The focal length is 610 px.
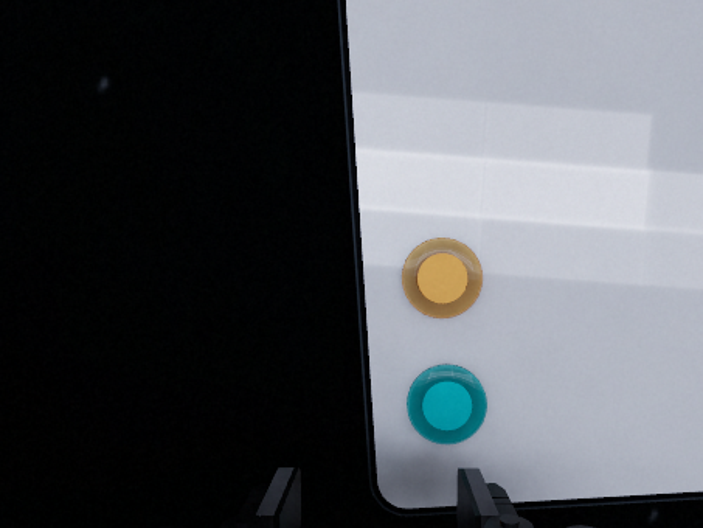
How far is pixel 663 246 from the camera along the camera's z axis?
221 mm

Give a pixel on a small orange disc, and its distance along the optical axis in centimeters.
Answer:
(429, 286), 22.0 centimeters

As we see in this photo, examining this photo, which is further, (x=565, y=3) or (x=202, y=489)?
(x=202, y=489)

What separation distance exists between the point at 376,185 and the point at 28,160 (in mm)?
132

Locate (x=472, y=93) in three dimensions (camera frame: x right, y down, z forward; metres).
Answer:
(0.045, -0.062, 0.221)

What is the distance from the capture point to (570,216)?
222 mm

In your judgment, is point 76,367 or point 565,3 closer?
point 565,3

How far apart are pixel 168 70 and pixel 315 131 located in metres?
0.059

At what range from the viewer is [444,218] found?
0.225 m

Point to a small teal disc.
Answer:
[436, 399]

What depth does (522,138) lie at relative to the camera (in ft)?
0.726

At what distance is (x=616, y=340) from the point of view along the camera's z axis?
0.224 metres

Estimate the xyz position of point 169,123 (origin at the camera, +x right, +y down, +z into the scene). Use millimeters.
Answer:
(-68, -53, 233)

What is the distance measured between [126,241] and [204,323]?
0.140 ft

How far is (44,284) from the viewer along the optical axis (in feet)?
0.786

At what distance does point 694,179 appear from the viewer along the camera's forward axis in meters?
0.219

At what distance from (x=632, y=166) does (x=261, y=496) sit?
0.564 ft

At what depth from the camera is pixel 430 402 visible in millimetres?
222
